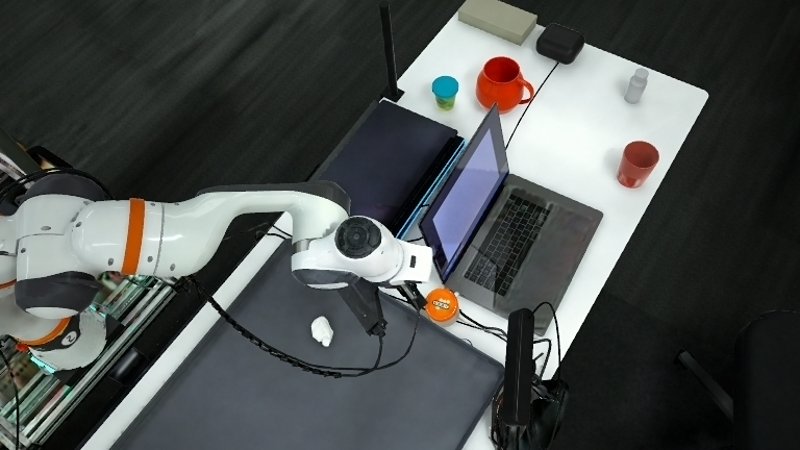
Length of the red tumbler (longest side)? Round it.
0.1 m
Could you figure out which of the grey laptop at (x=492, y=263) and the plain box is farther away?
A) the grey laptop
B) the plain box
B
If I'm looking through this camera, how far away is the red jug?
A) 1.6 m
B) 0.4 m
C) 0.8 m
A
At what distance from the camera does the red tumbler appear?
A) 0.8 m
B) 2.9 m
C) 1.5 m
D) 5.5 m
C
